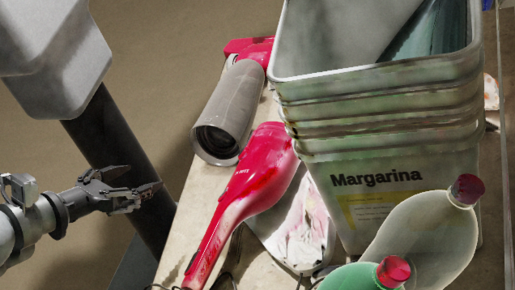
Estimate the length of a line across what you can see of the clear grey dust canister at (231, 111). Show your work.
True size ≈ 9.5 cm
Endpoints: (208, 101), (254, 121)
Size in pixels = √((254 − 208)² + (121 − 101)²) = 50 px
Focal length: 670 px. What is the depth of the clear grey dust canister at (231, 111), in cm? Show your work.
Distance = focal length × true size / size in pixels = 670 × 9.5 / 50 = 127.3 cm
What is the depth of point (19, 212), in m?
0.99
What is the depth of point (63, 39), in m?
1.32
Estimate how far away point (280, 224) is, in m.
1.13
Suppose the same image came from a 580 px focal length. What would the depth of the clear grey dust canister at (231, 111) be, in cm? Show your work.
Distance = focal length × true size / size in pixels = 580 × 9.5 / 50 = 110.2 cm
